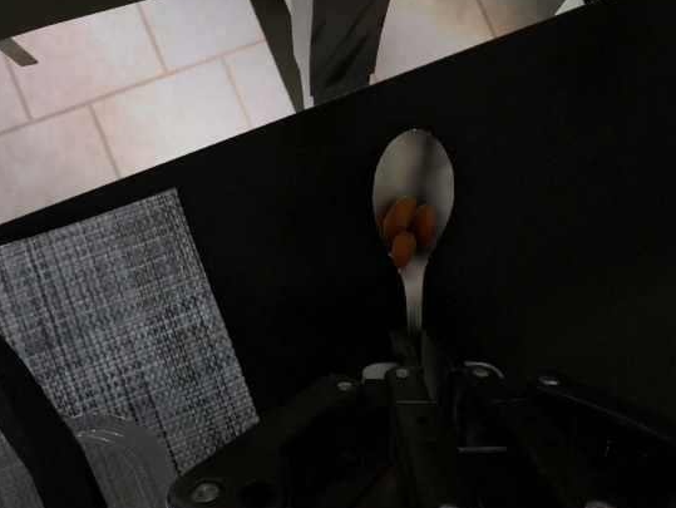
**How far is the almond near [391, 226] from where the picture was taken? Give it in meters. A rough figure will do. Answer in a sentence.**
It's about 0.17 m away.

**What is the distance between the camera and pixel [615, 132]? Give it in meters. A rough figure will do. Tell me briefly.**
Estimated at 0.19 m.

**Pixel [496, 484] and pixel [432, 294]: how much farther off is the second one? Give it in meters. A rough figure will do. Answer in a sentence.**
Pixel [432, 294] sits 0.10 m further back.

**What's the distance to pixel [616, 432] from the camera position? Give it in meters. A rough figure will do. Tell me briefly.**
Looks like 0.10 m.

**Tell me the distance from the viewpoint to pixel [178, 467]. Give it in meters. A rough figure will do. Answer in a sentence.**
That's 0.16 m.

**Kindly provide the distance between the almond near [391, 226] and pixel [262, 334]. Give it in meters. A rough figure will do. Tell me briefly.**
Straight line: 0.07 m.

